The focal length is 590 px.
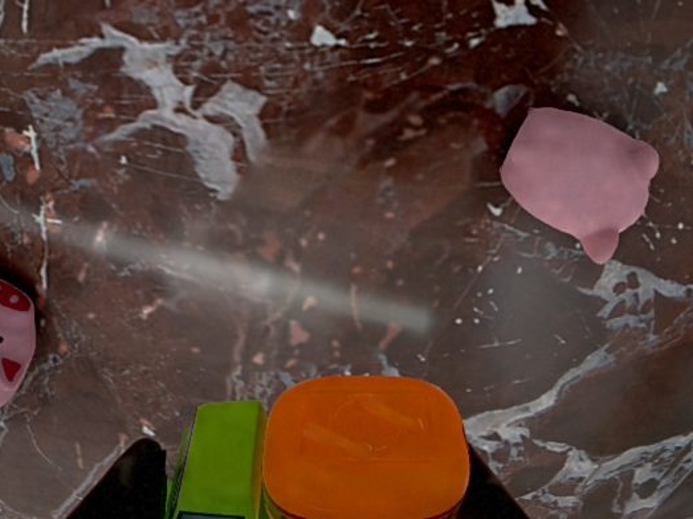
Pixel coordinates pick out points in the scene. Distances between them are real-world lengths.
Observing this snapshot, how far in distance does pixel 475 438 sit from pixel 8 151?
0.180m

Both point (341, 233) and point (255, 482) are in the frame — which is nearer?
point (255, 482)

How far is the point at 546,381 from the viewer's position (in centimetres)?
19.3

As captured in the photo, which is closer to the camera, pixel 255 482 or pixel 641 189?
pixel 255 482

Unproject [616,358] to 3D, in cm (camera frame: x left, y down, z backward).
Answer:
(-9.5, 3.7, -19.1)

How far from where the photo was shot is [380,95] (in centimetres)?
14.6

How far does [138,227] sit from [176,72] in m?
0.046

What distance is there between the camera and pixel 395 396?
0.084 meters

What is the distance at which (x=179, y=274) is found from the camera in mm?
165

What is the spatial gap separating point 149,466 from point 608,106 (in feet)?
0.474

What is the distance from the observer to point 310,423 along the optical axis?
7.8 cm

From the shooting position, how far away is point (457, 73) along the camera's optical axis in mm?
144

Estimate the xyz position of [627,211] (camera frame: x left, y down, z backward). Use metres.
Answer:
(-0.072, -0.011, -0.138)

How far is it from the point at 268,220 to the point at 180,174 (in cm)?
2.7

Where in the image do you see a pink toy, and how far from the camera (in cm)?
(581, 174), 13.2 cm

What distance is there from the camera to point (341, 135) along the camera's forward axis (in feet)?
0.491

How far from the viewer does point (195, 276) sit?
16.6 cm

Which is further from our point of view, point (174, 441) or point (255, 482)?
point (174, 441)
